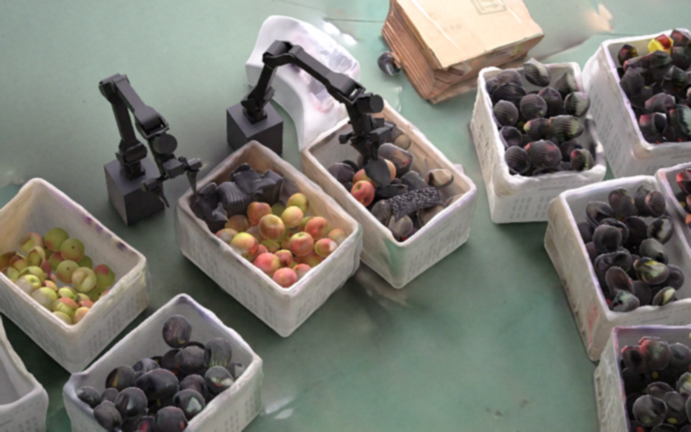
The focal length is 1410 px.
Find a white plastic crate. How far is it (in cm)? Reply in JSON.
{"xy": [270, 296], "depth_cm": 430.2}
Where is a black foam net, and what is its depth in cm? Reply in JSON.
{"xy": [384, 176], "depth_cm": 443.3}
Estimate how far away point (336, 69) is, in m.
4.836
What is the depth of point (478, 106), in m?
4.868
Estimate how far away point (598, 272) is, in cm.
449.5
